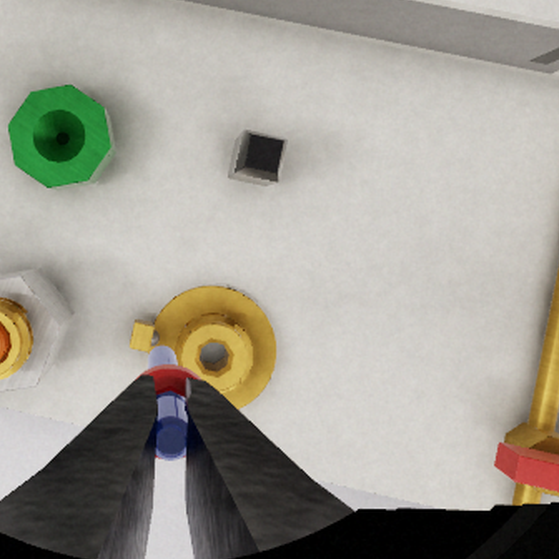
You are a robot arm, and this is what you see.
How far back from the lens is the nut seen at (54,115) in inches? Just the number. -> 8.4
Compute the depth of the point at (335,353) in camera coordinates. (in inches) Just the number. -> 10.0
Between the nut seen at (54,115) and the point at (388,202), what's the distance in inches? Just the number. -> 4.7
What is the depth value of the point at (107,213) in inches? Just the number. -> 9.4
